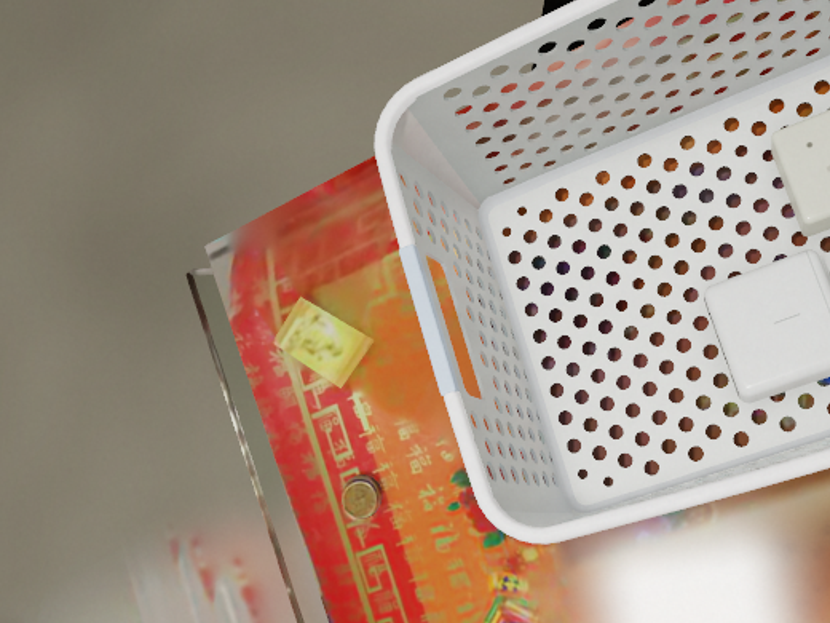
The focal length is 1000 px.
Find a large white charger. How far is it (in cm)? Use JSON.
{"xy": [771, 342], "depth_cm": 46.4}
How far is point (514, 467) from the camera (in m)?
0.452
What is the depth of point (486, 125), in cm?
47.6
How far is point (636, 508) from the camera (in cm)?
39.0
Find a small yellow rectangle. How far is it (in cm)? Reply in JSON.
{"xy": [320, 347], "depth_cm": 58.0}
